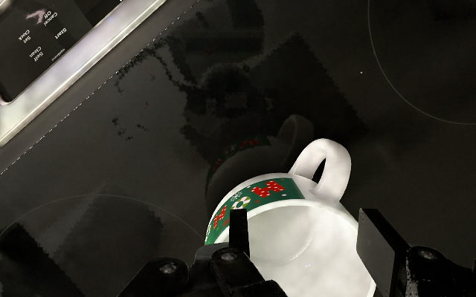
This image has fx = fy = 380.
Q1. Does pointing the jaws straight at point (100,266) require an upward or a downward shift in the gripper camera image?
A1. It's down.

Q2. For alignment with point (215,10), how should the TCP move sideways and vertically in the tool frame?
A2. About 44 mm left and 107 mm up.

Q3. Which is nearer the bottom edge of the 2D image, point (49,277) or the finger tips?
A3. Point (49,277) is closer to the bottom edge than the finger tips.

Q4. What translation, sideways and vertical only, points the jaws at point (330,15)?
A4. Move 47 mm right and 104 mm up.

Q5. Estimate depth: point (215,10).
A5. Approximately 291 mm.

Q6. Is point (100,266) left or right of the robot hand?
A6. For point (100,266), it's left.

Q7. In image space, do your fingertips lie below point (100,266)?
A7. No.

